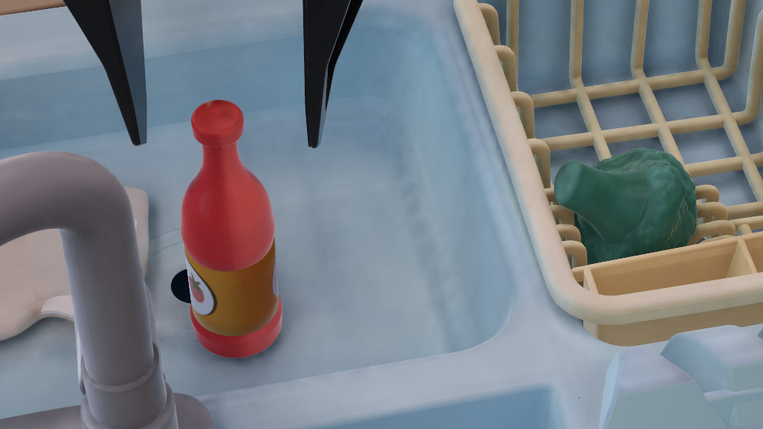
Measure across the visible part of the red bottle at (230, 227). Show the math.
Physical size ≈ 3.2 cm
Edges: (181, 233), (274, 223)
Size in pixels = √((274 - 181)² + (233 - 223)²) = 94 px
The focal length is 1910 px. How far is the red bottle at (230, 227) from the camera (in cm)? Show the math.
Distance from the camera = focal length · physical size / size in pixels = 1910 · 3.2 / 94 = 65.0 cm
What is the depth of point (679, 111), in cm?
77.7
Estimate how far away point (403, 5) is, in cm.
74.3
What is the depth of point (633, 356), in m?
0.597
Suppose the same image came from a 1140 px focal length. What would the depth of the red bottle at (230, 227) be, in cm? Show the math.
Distance from the camera = focal length · physical size / size in pixels = 1140 · 3.2 / 94 = 38.8 cm
